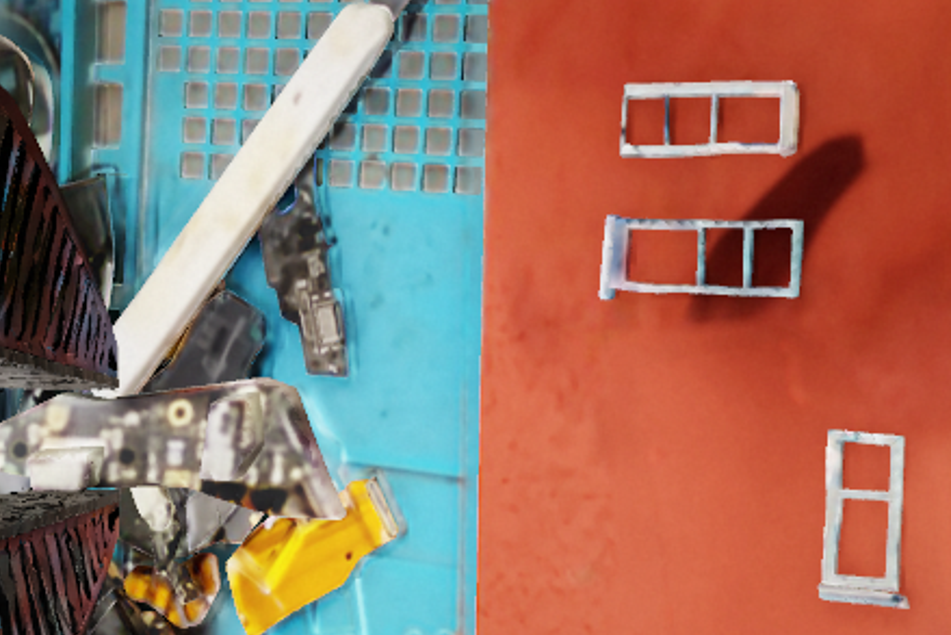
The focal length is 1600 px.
What distance along the pointing axis separates the jaws from the white sim tray @ x=728, y=89? Use cm.
12.0 cm
Say how far the tool tip is from the red mat @ x=679, y=438. Use cm.
14.3 cm
What's the horizontal offset of the white sim tray @ x=728, y=89 from the tool tip in this view? Use cm.
right by 7.2 cm
How far into the scene is the white handled knife, counting from the camera? Use cm.
34.7 cm
